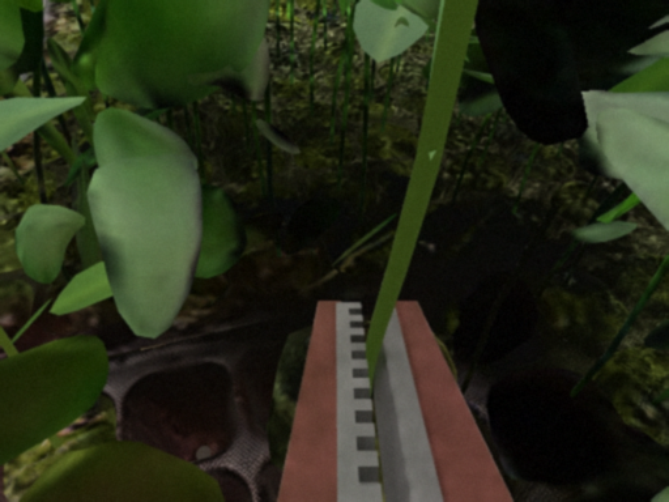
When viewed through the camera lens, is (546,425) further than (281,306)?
No

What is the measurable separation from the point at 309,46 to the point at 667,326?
367mm

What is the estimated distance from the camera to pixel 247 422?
0.570 feet

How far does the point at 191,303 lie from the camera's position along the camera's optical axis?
211 millimetres

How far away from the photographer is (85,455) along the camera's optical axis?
10.9cm

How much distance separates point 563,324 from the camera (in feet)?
0.667

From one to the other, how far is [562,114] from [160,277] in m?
0.072

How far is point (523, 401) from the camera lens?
169 millimetres

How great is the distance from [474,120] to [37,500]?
0.993 feet

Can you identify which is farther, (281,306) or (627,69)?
(281,306)

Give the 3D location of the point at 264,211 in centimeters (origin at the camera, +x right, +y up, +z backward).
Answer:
(-3.6, 2.1, -25.2)

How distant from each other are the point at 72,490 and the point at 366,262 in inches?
5.87

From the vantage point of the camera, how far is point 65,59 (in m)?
0.178

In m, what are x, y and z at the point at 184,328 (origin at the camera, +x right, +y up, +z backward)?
(-0.062, -0.032, -0.201)

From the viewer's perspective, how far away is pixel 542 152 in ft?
0.967

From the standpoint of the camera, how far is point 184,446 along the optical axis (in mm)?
207

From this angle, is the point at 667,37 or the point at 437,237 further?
the point at 437,237

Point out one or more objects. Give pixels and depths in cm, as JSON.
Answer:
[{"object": "seedling", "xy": [50, 241], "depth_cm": 12.3}]
